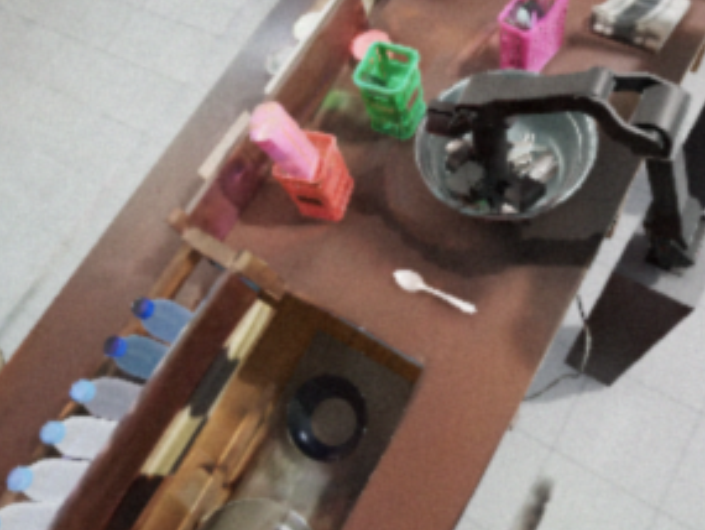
pixel (444, 97) distance to camera ... 110 centimetres
closest between pixel (307, 154) and pixel (688, 236) ... Pixel (688, 236)
pixel (520, 45) camera distance ... 109 centimetres
pixel (629, 256) distance from lens ... 103 centimetres
3D dist pixel (629, 256) to pixel (688, 236) ... 14 centimetres
measured depth of pixel (456, 164) ... 103 centimetres
